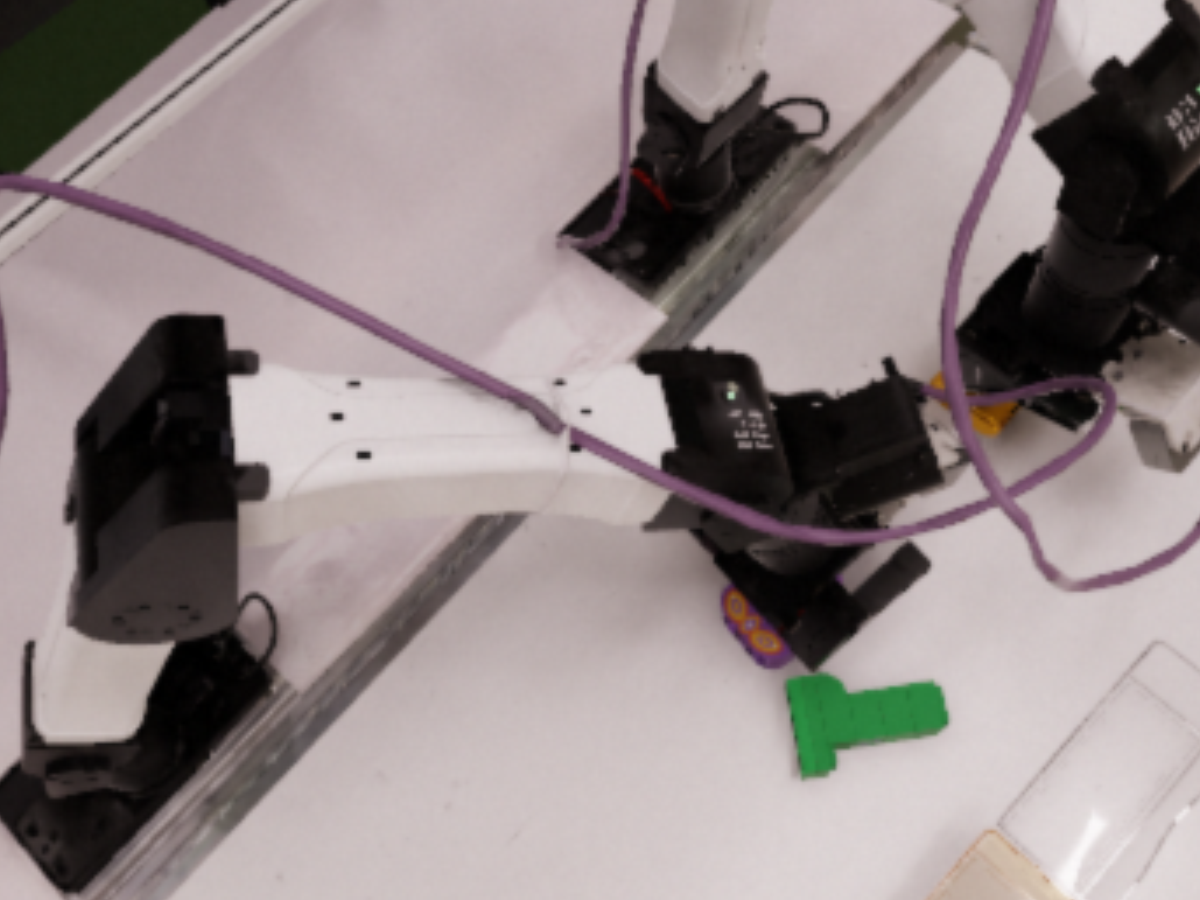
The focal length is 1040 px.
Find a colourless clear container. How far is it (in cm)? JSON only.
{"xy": [1089, 782], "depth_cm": 68.7}
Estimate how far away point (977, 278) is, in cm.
83.6
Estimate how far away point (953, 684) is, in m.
0.722
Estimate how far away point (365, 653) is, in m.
0.796
